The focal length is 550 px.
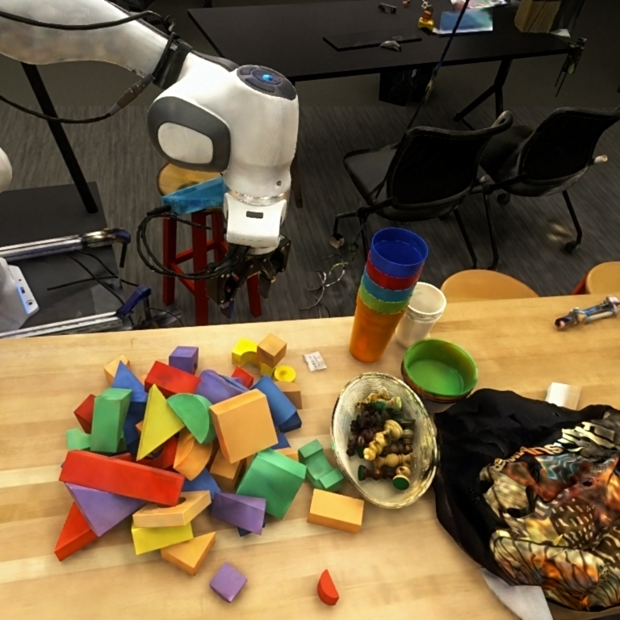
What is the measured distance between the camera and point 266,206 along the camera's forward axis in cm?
67.9

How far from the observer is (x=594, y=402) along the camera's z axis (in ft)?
3.326

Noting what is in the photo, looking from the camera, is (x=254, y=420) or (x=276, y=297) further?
(x=276, y=297)

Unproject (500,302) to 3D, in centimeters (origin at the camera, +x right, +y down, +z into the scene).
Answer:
(40.6, -1.6, 117.0)

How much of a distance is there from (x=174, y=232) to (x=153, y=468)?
1.459 meters

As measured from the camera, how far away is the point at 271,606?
71.8cm

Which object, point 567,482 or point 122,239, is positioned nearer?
point 567,482

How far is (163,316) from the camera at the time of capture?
4.228ft

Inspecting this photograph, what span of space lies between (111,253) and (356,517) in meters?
0.893

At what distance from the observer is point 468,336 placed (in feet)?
3.581

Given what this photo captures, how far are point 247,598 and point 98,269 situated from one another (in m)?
0.850

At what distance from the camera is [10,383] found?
89.9cm

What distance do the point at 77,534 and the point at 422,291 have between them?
68.5 centimetres

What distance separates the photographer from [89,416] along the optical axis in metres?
0.790

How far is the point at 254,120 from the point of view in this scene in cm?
60.8

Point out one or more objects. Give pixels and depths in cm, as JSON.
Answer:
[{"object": "chair", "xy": [423, 166], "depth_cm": 209.8}, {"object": "blue cup", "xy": [398, 251], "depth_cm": 90.6}, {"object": "orange block", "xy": [273, 356], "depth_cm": 91.2}]

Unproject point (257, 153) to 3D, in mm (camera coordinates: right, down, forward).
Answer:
(-60, -180, 631)

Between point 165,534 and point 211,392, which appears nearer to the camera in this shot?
point 165,534
